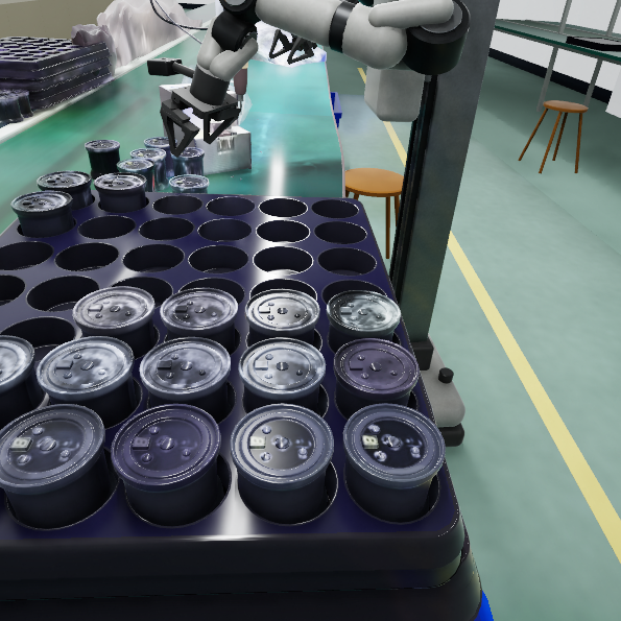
(1) dist point (297, 41) to the black cylinder at pixel (121, 189)? Answer in metres.
Solution: The estimated distance from the black cylinder at pixel (121, 189) to point (297, 41) is 0.913 meters.
(2) dist point (538, 548) to point (176, 583)? Answer in metres.
Solution: The estimated distance from point (176, 583) to point (538, 548) is 1.199 meters.
(3) dist point (245, 68) to point (290, 486)? Answer in metres.
Solution: The estimated distance from point (290, 486) to point (245, 68) is 1.004 meters.
(4) dist point (445, 490) to point (306, 488)? Answer in metres.
Solution: The estimated distance from point (306, 488) to point (445, 490) is 0.105 meters.
(5) Between point (245, 68) and the black cylinder at pixel (121, 189), what's closest to the camera?
Solution: Between point (245, 68) and the black cylinder at pixel (121, 189), the one closer to the camera is the black cylinder at pixel (121, 189).
